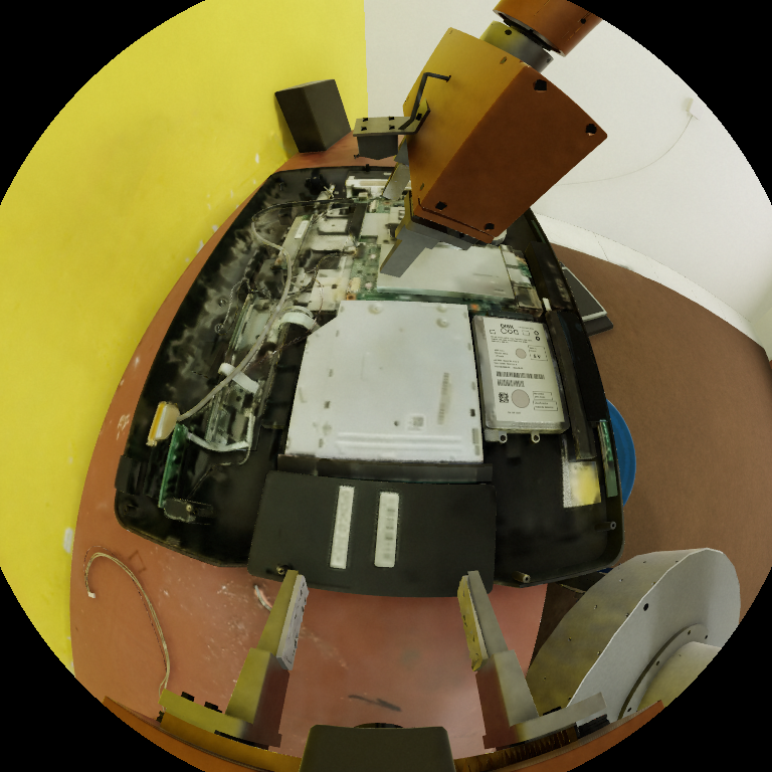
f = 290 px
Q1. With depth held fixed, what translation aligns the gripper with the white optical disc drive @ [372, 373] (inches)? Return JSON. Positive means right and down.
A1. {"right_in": -0.3, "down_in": -2.1}

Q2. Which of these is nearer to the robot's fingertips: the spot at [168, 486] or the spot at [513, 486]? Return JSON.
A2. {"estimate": "spot at [513, 486]"}

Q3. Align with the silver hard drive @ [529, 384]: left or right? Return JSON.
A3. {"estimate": "right"}

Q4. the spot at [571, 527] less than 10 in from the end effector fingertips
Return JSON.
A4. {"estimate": true}

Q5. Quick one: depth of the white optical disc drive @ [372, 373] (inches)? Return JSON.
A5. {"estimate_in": 8.1}

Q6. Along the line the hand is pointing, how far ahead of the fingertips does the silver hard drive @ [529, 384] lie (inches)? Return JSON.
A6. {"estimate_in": 5.0}

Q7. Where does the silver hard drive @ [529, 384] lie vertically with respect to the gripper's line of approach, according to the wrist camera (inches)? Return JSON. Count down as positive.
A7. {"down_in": -1.8}

